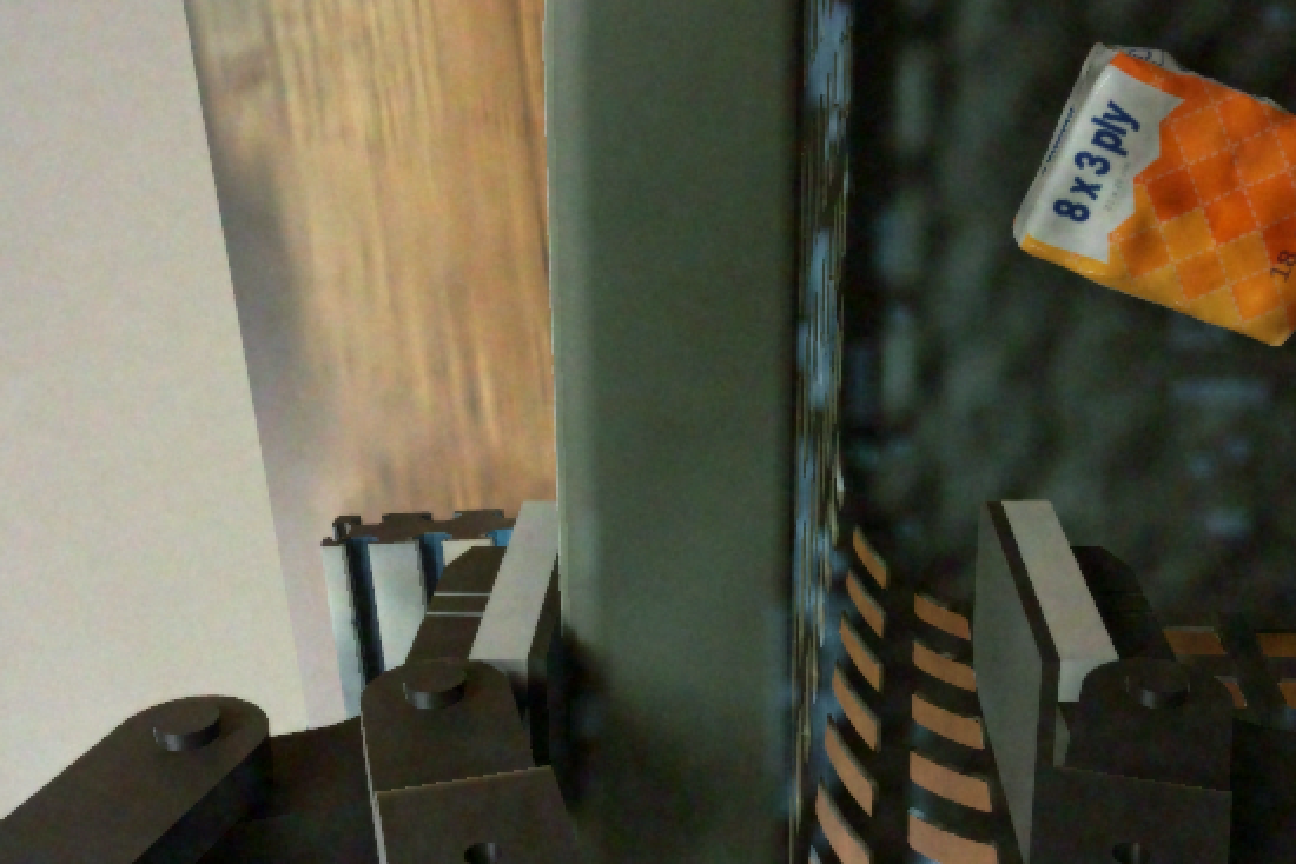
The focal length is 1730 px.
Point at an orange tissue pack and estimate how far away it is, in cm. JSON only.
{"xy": [1200, 213], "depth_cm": 41.5}
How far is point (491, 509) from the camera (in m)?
0.502
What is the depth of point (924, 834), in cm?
54.0
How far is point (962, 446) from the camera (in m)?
0.465
